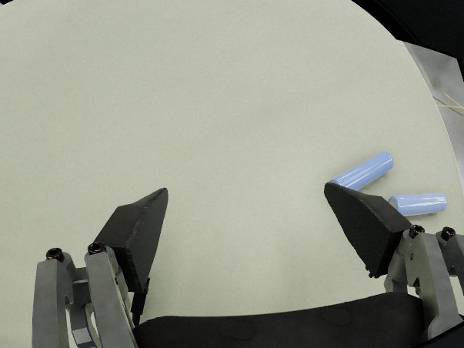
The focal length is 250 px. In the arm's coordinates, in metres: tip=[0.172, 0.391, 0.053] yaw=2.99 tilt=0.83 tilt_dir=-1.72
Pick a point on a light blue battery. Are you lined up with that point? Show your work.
Light blue battery: at (428, 200)
Where the gripper would land, going straight down: (240, 216)
Offset right in the image: about 0.163 m
Offset up in the image: about -0.005 m (measured in the arm's xy plane; from this camera angle, the point appears above the landing spot)
Image right, in the arm's axes = (cos(yaw), sin(yaw)) = (cos(2.99), sin(2.99)) = (-0.989, 0.151)
Image up, in the arm's axes = (-sin(yaw), cos(yaw)) = (-0.151, -0.989)
Move = offset right * image right + offset up * image up = 0.163 * (-0.989, 0.151) + (-0.005) * (-0.151, -0.989) = (-0.160, 0.030) m
Target = tip + move = (0.172, 0.391) + (-0.160, 0.030) = (0.012, 0.421) m
Distance to move = sqrt((-0.160)^2 + 0.030^2) = 0.163 m
Lined up (within 0.02 m)? 0.163 >= 0.02, so no
